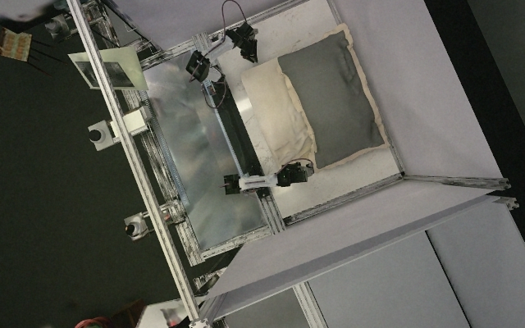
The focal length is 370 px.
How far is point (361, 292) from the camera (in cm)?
206.8
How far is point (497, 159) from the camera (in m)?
2.758
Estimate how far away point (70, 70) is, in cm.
306.5
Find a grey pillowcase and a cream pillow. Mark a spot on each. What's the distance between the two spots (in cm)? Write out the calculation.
Grey pillowcase: pixel (346, 114), depth ≈ 190.9 cm
Cream pillow: pixel (273, 113), depth ≈ 203.9 cm
Difference in the image plane ≈ 37.0 cm
Depth difference = 203.9 - 190.9 = 13.0 cm
Total distance = √(difference in the image plane² + depth difference²) = √(37.0² + 13.0²) = 39.2 cm
